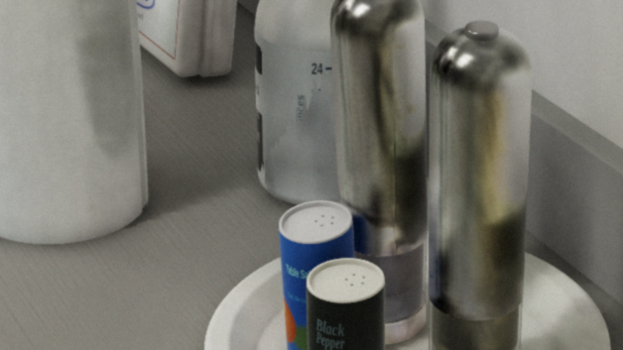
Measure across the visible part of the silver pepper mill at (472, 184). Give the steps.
Real span ≈ 5.1 cm
Opposite edges: (428, 184), (527, 185)
Apparent span = √((527 - 428)² + (185 - 184)²) = 99 px
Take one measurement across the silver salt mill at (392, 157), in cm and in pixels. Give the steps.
Real span ≈ 5.0 cm
Opposite edges: (336, 159), (426, 157)
Apparent span = √((426 - 336)² + (159 - 157)²) = 90 px
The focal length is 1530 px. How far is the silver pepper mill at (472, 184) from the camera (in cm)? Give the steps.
Distance = focal length × real span / apparent span = 1530 × 5.1 / 99 = 78.8 cm
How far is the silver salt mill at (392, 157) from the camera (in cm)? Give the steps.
Distance = focal length × real span / apparent span = 1530 × 5.0 / 90 = 85.0 cm
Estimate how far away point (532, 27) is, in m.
0.975
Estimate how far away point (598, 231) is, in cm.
92.3
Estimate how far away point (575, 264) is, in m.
0.955
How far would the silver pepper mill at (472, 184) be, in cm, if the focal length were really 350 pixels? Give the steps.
Distance = focal length × real span / apparent span = 350 × 5.1 / 99 = 18.0 cm
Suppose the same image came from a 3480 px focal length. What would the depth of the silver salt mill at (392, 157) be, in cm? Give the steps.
Distance = focal length × real span / apparent span = 3480 × 5.0 / 90 = 193.3 cm
